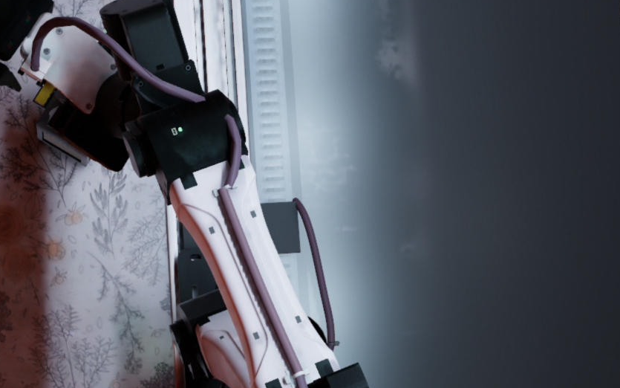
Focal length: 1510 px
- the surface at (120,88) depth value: 1.25 m
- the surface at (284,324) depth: 1.09 m
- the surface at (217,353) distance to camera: 1.31 m
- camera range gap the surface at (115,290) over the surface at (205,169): 0.38 m
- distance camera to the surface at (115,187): 1.52 m
